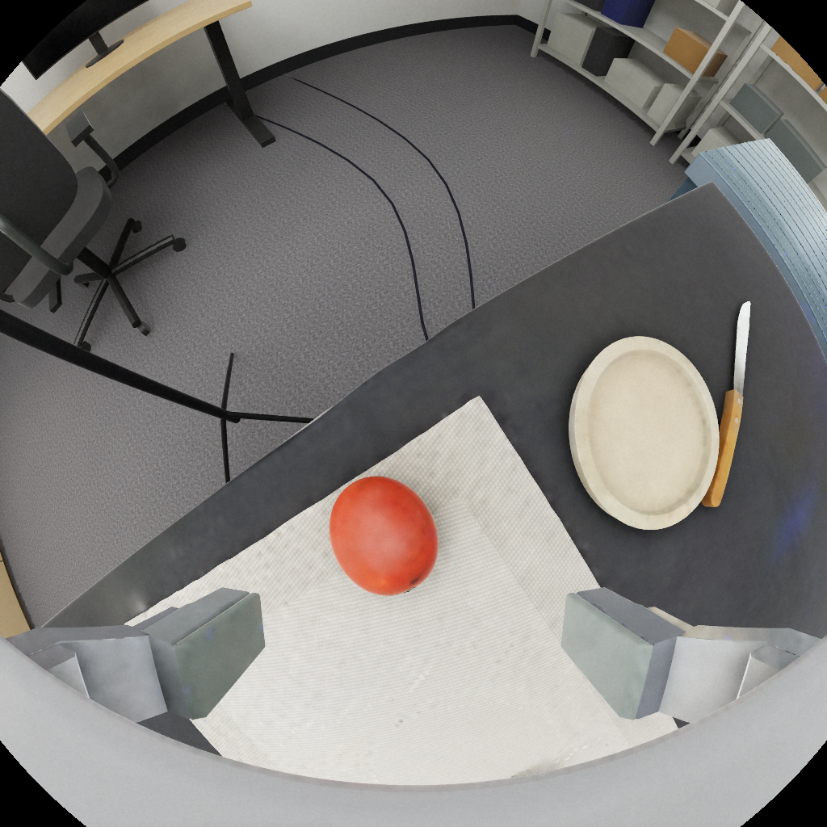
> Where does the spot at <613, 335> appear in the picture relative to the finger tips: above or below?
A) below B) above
B)
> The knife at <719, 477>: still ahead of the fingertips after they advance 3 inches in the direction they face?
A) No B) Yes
B)
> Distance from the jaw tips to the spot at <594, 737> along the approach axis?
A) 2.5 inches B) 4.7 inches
B)
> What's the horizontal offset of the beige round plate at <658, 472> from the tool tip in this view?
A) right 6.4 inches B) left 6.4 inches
A)
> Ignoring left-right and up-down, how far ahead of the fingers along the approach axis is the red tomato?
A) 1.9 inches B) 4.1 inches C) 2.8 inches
C)
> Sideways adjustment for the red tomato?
Left 0.5 inches
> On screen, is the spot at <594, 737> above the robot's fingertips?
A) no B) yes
A)
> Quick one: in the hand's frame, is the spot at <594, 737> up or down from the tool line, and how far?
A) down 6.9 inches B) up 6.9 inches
A)
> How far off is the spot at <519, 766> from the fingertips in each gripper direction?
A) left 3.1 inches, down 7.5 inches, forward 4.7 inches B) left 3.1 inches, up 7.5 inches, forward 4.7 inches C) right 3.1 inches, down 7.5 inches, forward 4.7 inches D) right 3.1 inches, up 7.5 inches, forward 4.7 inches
C)
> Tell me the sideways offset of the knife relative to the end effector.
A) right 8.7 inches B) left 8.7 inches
A)
